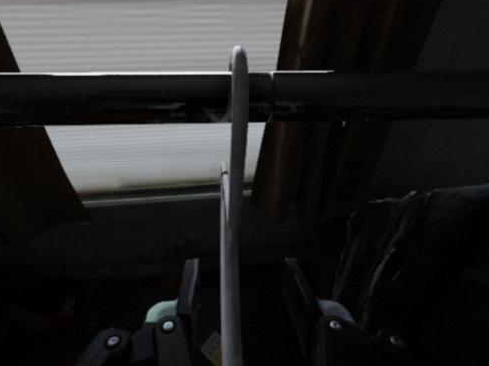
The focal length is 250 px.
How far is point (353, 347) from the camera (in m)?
0.084
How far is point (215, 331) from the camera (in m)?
1.058
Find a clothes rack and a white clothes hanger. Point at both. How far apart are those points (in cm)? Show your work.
Clothes rack: pixel (167, 102), depth ≈ 11.0 cm
White clothes hanger: pixel (231, 359), depth ≈ 12.7 cm
Gap across the image ≈ 13.0 cm
Depth gap = 12.7 - 11.0 = 1.7 cm
Distance = √(gap across the image² + depth gap²) = √(13.0² + 1.7²) = 13.1 cm
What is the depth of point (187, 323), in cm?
10.0
